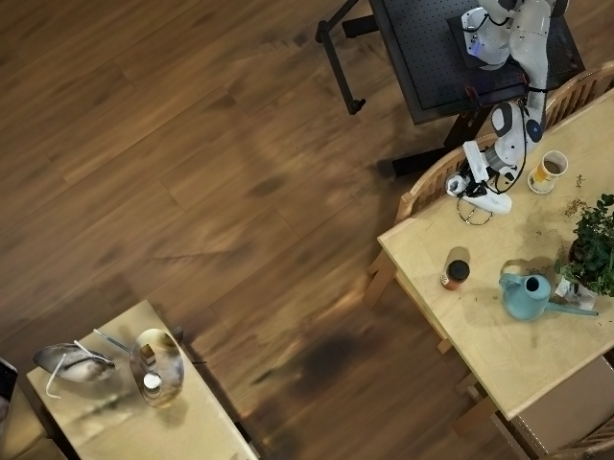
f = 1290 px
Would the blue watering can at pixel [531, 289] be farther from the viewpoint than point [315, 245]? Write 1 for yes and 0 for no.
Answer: 0
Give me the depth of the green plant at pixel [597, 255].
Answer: About 4.33 m.
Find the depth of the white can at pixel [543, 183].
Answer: 4.44 m.
